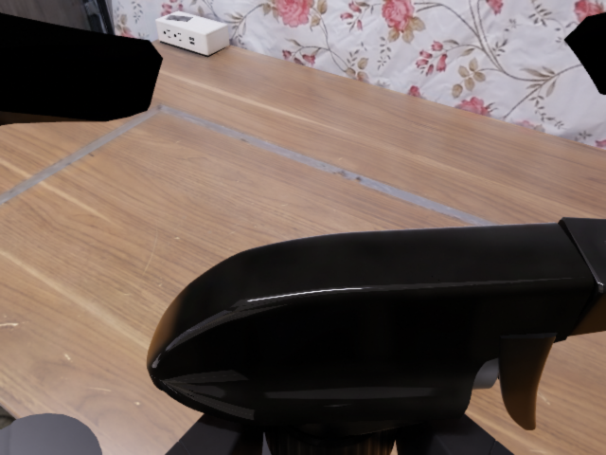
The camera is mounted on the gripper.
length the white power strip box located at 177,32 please 15.6 centimeters
